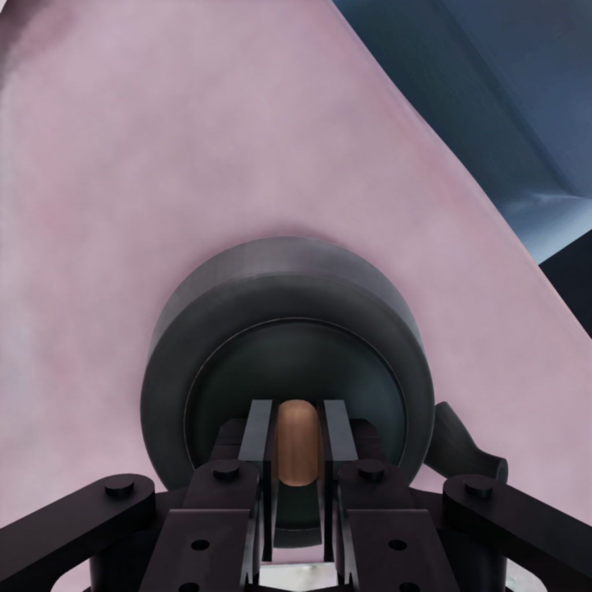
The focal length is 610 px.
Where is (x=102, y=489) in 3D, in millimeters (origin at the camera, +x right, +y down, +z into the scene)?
(-34, 34, 107)

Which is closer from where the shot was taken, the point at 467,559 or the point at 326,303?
the point at 467,559

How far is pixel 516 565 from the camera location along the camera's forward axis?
0.248m

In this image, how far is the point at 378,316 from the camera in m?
0.174

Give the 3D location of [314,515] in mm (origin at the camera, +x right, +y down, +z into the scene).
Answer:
(5, 60, 166)

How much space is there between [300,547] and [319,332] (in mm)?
74

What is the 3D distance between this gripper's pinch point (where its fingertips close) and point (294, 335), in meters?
0.028

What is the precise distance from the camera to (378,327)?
0.174m

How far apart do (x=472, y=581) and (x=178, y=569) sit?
54mm

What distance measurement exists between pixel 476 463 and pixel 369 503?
0.093 metres

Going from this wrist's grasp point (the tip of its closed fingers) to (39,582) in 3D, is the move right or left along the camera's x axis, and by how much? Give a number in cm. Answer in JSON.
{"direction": "left", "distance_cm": 3.7}

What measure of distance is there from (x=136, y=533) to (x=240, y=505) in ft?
0.061

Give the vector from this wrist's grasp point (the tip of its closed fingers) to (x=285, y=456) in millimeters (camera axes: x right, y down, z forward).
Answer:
(-3, 2, -2)

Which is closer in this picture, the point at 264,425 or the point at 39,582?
the point at 39,582

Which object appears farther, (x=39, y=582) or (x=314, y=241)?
(x=314, y=241)

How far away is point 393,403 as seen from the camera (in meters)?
0.161

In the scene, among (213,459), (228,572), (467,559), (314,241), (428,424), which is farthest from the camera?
(314,241)

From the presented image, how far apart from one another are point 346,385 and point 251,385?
2.5 centimetres

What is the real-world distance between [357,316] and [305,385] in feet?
0.091

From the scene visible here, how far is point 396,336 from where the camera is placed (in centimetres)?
17.5

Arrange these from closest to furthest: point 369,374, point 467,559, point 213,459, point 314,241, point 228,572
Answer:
point 228,572
point 467,559
point 213,459
point 369,374
point 314,241

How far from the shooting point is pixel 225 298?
0.172 m

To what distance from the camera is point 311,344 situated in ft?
0.516

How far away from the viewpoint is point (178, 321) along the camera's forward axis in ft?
0.571

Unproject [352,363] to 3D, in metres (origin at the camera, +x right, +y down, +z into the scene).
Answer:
(0.015, 0.017, 0.158)

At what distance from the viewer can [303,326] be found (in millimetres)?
157

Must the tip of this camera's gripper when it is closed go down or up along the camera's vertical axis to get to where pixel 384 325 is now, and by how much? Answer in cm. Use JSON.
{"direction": "up", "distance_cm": 2.9}
